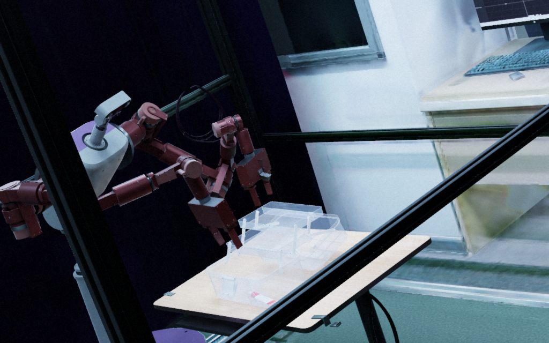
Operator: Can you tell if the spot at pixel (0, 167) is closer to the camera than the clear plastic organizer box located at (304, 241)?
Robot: nope
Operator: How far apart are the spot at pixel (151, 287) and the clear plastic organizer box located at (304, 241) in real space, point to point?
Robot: roughly 1.64m
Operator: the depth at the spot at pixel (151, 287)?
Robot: roughly 5.04m
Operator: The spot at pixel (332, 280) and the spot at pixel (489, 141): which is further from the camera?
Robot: the spot at pixel (489, 141)
